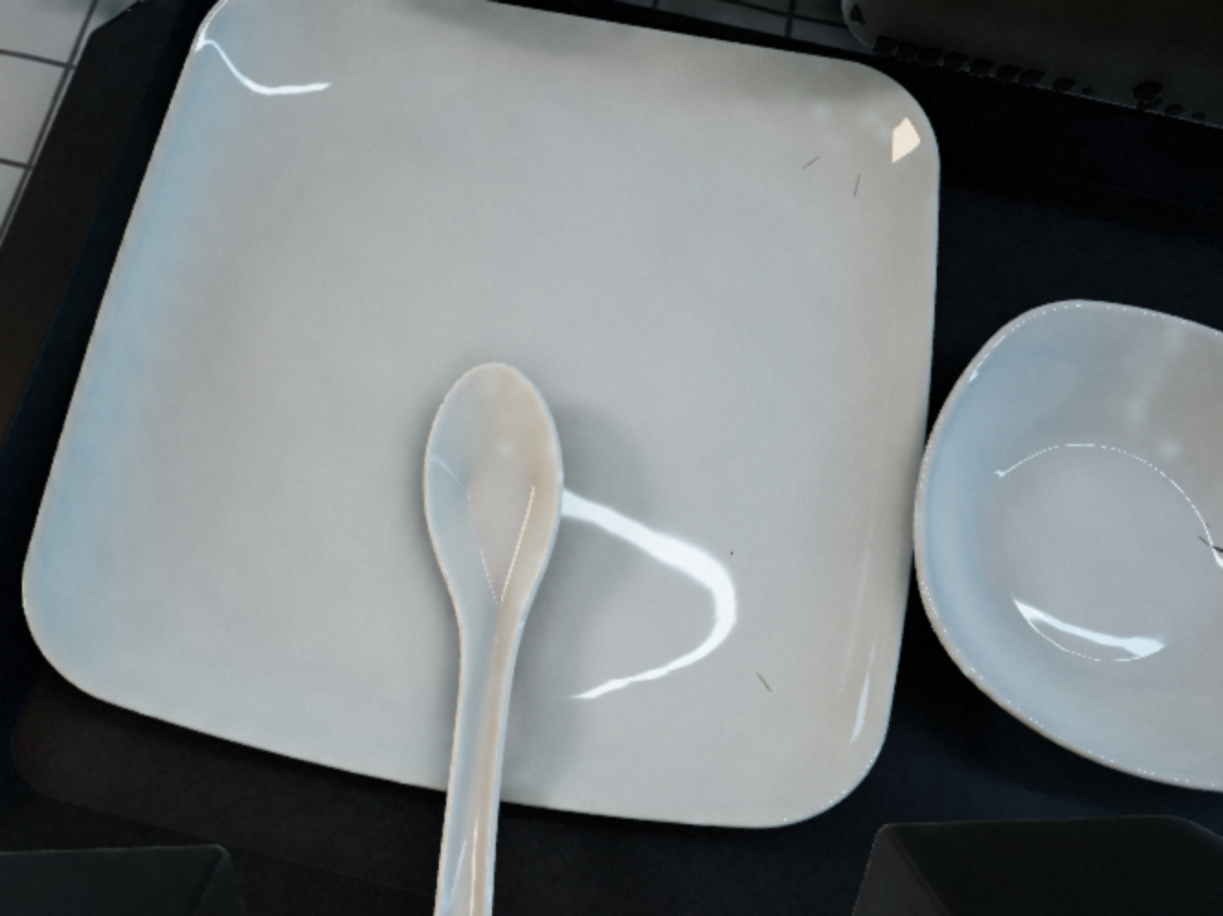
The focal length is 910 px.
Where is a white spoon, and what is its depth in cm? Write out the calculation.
Position in the image: (491, 590)
Edge pixels: (493, 362), (493, 893)
Size in pixels = 893 - 362 = 531 px
Real size: about 13.8 cm
Distance = focal length * real size / size in pixels = 910 * 13.8 / 531 = 23.6 cm
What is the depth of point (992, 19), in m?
0.281
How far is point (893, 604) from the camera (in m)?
0.244
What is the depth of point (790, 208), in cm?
28.6
